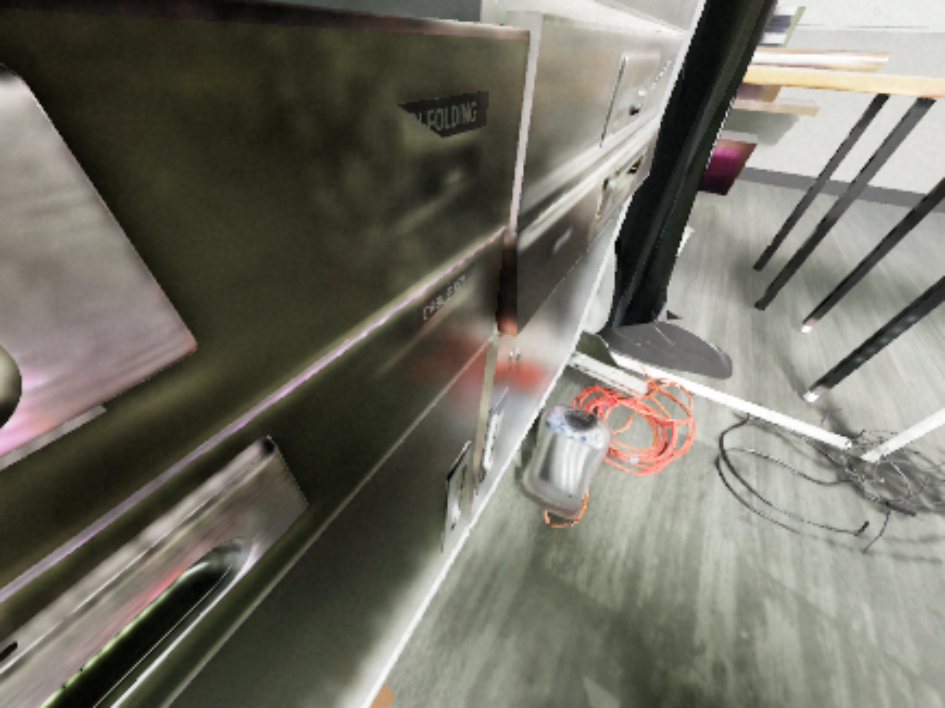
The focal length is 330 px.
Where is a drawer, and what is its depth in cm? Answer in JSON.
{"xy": [122, 591], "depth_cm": 8.4}
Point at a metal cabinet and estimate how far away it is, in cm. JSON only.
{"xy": [348, 624], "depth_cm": 25.7}
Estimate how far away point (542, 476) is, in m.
0.779
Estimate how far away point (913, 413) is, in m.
1.049
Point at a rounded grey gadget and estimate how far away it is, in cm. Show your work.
Position in the image: (578, 437)
Opposite edges: (538, 507), (585, 410)
Size in the image = √((585 - 538)² + (507 - 410)²) = 108 px
Physical size ≈ 26.2 cm
Depth = focal length · physical size / size in the image = 330 · 26.2 / 108 = 80.1 cm
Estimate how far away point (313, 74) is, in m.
0.080
